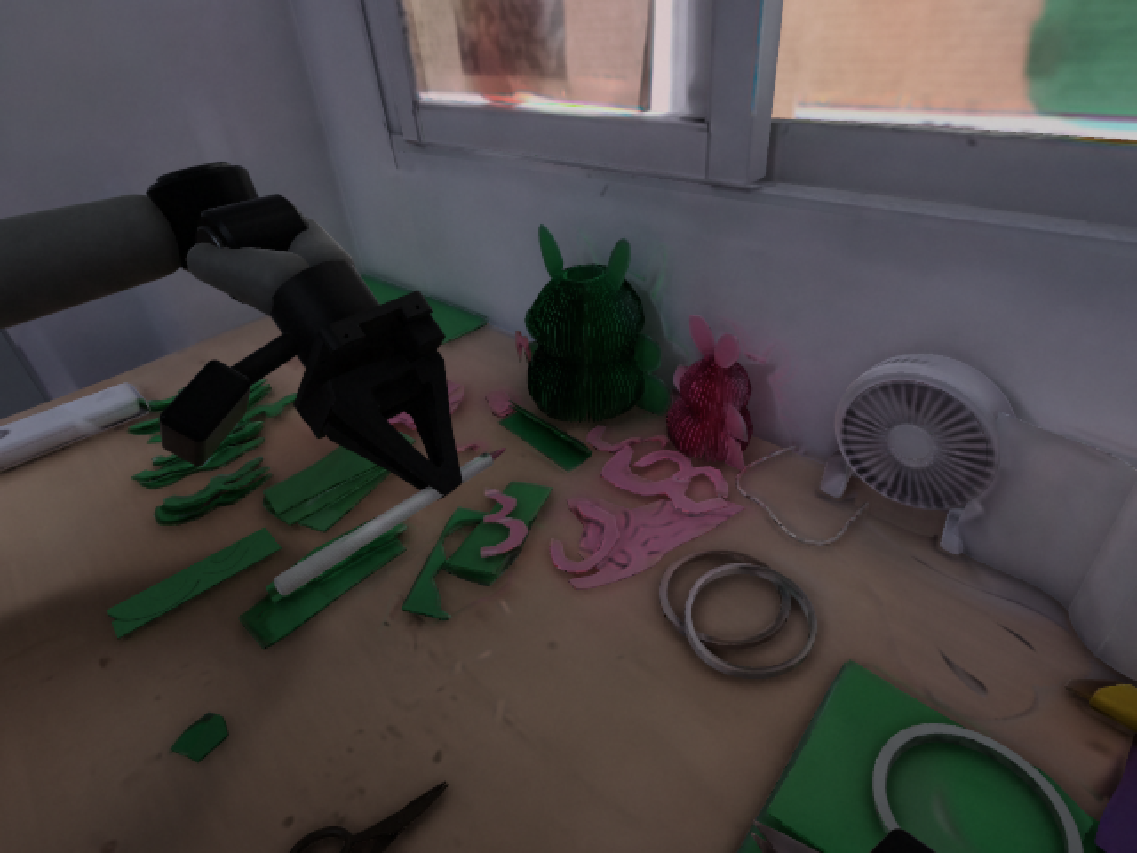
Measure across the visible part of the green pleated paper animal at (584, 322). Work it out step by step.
Physical size ≈ 12.5 cm
Endpoints: (515, 336), (642, 311)
Size in pixels = √((642 - 515)² + (336 - 311)²) = 129 px
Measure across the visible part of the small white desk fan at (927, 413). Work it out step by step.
Physical size ≈ 11.2 cm
Endpoints: (891, 498), (951, 359)
Size in pixels = √((951 - 891)² + (498 - 359)²) = 151 px
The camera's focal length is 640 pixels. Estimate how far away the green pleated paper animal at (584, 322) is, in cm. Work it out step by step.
Depth = focal length × physical size / size in pixels = 640 × 12.5 / 129 = 62.0 cm
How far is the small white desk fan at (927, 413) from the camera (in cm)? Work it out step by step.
Depth = focal length × physical size / size in pixels = 640 × 11.2 / 151 = 47.5 cm
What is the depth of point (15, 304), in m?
0.383
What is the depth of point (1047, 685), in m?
0.373
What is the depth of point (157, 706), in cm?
41.0
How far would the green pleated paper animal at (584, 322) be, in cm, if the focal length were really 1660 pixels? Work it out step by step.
Depth = focal length × physical size / size in pixels = 1660 × 12.5 / 129 = 160.9 cm
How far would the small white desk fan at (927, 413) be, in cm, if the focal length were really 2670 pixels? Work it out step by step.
Depth = focal length × physical size / size in pixels = 2670 × 11.2 / 151 = 198.0 cm
